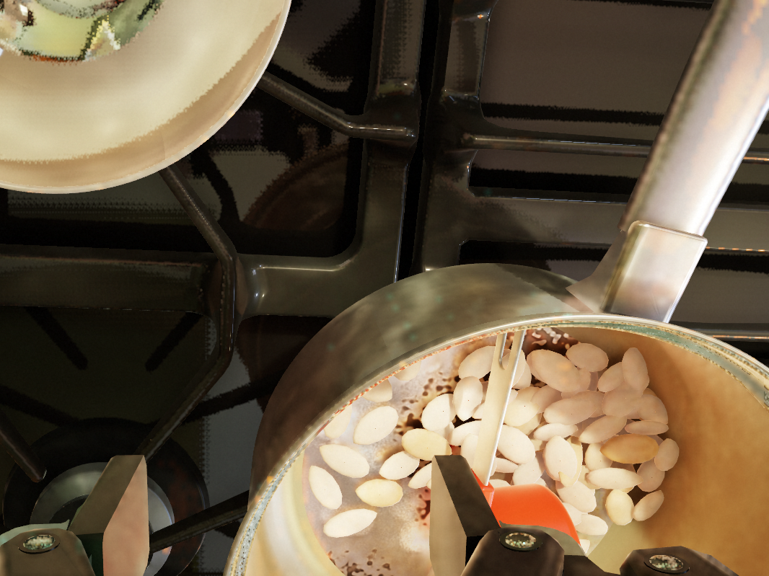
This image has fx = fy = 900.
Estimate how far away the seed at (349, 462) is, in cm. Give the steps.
Actual size ≈ 2.0 cm
Opposite edges: (319, 448), (368, 472)
Size in pixels = √((368 - 319)² + (472 - 448)²) = 55 px
Distance from the camera = focal length · actual size / size in pixels = 900 · 2.0 / 55 = 32.7 cm
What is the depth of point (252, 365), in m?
0.373
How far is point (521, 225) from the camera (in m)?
0.334
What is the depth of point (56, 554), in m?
0.125
